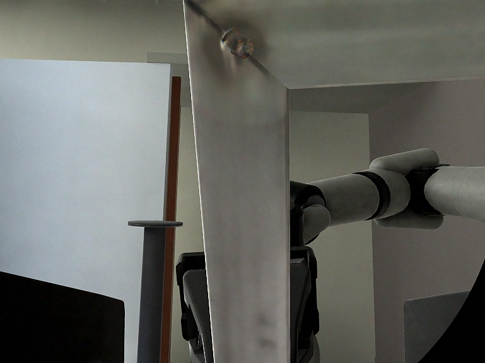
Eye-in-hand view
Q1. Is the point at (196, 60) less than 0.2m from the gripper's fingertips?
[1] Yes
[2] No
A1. [1] Yes

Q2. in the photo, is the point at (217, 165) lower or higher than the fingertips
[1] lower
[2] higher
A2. [2] higher

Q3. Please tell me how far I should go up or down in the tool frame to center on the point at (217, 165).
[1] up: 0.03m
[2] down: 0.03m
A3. [1] up: 0.03m

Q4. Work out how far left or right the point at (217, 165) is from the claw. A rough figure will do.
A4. Left: 0.01m

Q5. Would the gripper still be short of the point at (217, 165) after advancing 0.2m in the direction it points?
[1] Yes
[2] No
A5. [2] No

